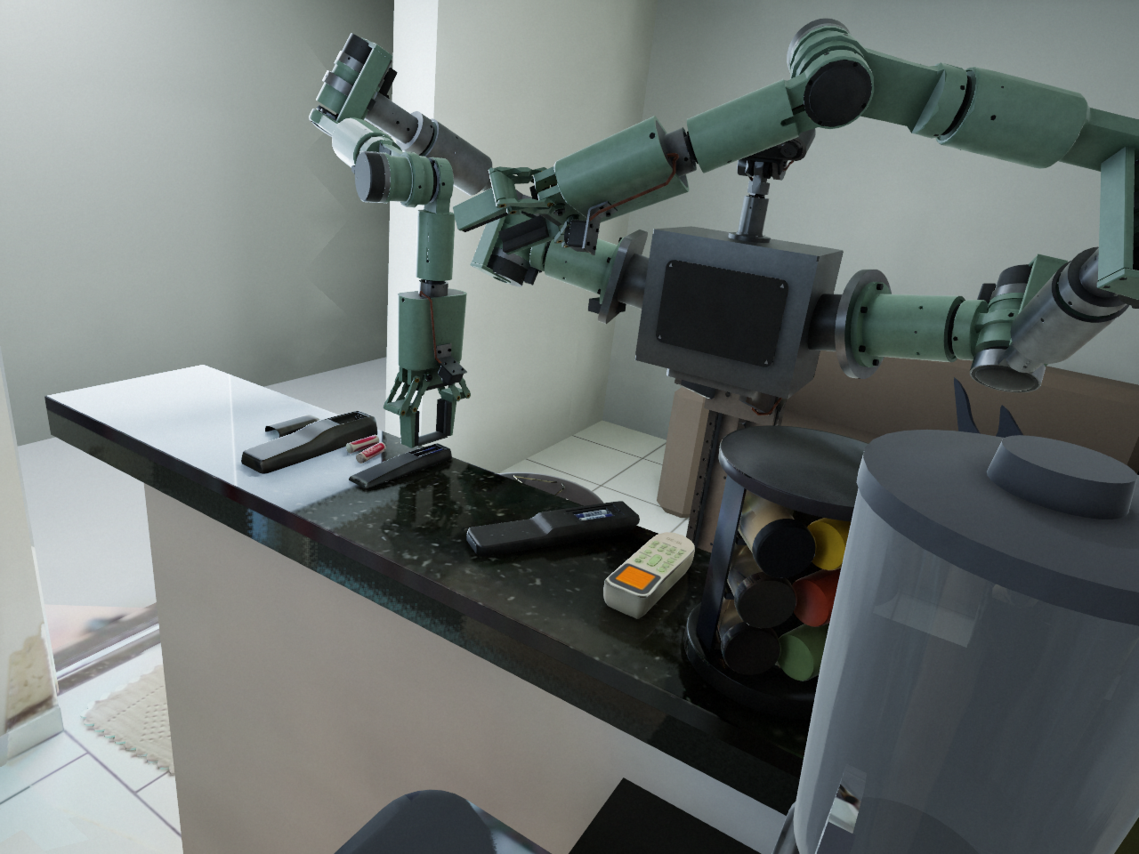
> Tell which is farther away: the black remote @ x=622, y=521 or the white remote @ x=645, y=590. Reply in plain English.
Between the black remote @ x=622, y=521 and the white remote @ x=645, y=590, the greater distance from the camera belongs to the black remote.
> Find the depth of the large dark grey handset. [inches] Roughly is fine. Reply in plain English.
The distance from the camera to the large dark grey handset is 42 in.
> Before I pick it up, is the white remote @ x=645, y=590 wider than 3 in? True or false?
False
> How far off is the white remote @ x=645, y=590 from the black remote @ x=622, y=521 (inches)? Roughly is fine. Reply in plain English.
The Euclidean distance from the black remote @ x=622, y=521 to the white remote @ x=645, y=590 measures 6 in.
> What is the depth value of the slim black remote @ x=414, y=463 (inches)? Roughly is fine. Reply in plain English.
The z-distance from the camera to the slim black remote @ x=414, y=463 is 39 in.
